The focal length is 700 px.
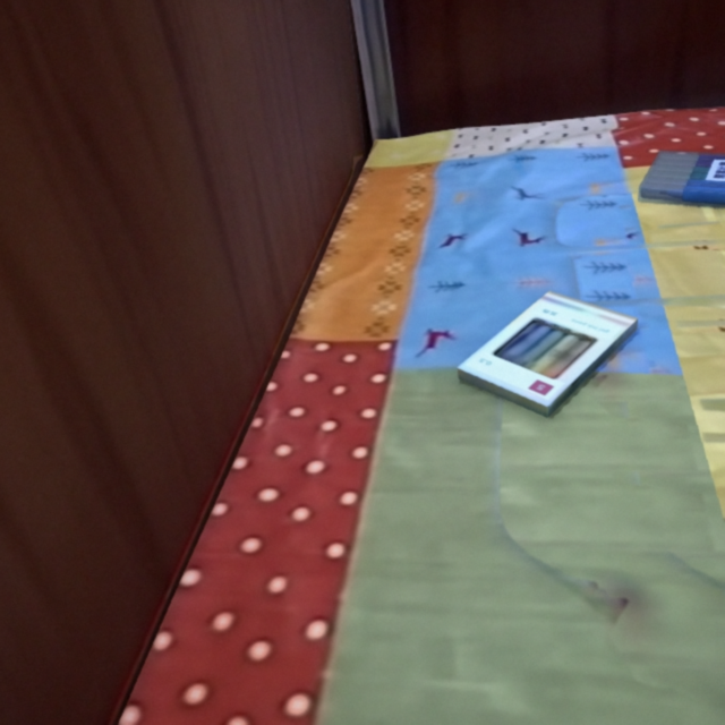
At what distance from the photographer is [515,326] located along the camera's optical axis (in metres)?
0.54

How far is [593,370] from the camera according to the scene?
498 millimetres

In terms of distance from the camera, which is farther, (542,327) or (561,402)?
(542,327)

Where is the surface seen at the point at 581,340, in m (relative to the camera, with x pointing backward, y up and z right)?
(-0.520, 0.016, 0.163)

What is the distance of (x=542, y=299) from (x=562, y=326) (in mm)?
42

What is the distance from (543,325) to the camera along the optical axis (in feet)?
1.78

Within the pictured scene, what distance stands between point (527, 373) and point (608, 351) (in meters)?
0.07

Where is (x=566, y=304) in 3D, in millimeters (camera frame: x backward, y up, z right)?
(-555, 46, 163)

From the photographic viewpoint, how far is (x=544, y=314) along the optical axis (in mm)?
549

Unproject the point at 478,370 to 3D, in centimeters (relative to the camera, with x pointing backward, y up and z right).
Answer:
(-50.6, -0.6, 8.4)

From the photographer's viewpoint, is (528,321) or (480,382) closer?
(480,382)

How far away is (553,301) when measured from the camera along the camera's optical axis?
0.56 meters

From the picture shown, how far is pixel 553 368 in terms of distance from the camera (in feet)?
1.64

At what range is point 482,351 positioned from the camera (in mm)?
523

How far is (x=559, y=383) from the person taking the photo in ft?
1.58

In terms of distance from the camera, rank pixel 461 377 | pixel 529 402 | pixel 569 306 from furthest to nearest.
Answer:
pixel 569 306
pixel 461 377
pixel 529 402

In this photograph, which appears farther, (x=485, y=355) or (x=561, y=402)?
(x=485, y=355)

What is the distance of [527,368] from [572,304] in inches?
3.51

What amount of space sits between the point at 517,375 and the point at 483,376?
2.4cm

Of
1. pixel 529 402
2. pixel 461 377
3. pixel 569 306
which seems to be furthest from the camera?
pixel 569 306

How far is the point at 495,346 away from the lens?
52.6 cm

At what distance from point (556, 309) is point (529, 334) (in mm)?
36

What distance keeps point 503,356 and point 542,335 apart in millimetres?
38
